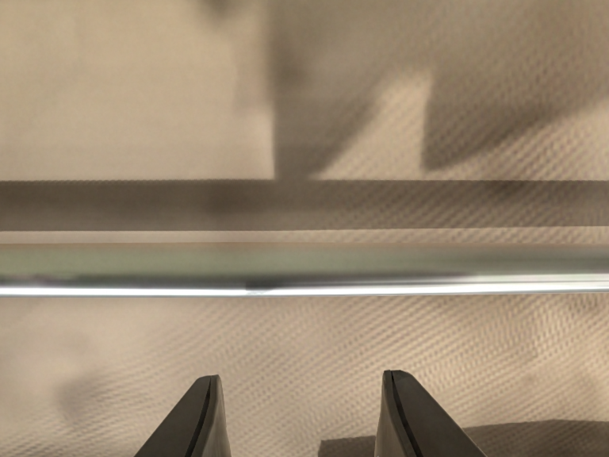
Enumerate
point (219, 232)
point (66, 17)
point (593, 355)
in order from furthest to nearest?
point (593, 355)
point (219, 232)
point (66, 17)

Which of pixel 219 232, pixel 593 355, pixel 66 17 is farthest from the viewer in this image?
pixel 593 355

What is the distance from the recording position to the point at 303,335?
0.15 meters

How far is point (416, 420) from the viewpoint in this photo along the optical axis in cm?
8.1

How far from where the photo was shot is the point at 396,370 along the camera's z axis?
0.10m

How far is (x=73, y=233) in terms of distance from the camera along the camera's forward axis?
131 millimetres

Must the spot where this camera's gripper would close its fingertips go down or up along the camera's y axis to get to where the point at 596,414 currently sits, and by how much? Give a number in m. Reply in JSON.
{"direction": "down", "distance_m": 0.020}

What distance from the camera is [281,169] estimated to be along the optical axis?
0.13m

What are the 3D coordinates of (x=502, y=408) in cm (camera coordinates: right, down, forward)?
(4.9, 4.5, 16.3)

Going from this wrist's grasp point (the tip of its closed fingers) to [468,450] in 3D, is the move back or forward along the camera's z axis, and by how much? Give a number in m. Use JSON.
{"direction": "back", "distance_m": 0.026}

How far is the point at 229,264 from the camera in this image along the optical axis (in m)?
0.12

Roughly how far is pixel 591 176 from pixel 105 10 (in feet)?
0.32

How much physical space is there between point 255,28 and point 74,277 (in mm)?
53

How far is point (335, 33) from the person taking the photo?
0.376ft

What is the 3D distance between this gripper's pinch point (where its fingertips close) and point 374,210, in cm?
4.8

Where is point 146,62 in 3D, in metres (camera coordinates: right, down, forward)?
(-0.028, -0.029, 0.115)

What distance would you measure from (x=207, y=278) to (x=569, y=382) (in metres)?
0.10

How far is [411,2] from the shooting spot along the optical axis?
0.11 metres

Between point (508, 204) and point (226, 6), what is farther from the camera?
point (508, 204)

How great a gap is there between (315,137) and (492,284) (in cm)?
4.2

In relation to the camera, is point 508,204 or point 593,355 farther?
point 593,355

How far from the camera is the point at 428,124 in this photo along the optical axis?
0.12 m

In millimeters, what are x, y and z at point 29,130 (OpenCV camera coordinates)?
(-50, -18, 120)

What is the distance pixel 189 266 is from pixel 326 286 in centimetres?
2.5

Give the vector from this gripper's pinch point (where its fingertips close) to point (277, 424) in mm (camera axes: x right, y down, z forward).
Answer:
(-6, 20, 62)

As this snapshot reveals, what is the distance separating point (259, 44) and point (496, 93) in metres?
0.04

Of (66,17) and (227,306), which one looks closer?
(66,17)
